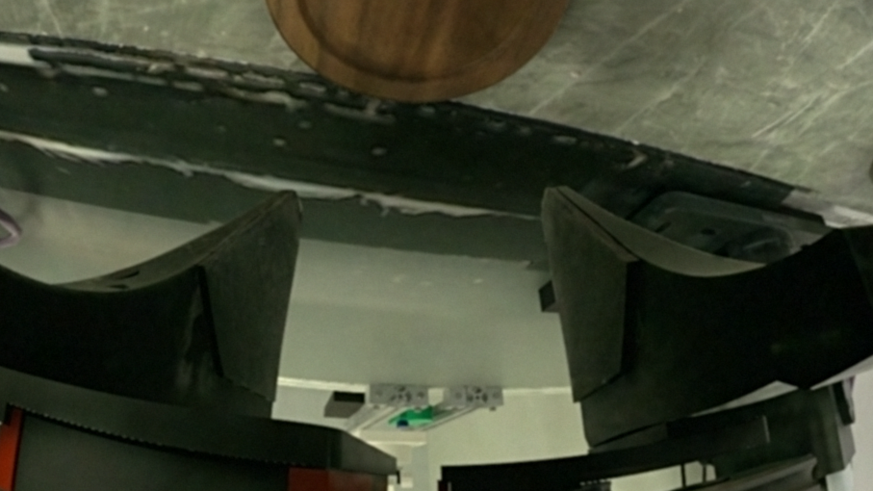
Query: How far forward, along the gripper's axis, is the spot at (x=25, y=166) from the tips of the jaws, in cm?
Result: 3.8 centimeters
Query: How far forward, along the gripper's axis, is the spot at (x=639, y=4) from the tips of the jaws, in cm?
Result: 4.8 centimeters
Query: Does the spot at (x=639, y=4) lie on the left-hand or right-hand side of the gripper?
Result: right
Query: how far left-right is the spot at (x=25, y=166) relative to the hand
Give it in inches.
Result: left by 8.2 inches
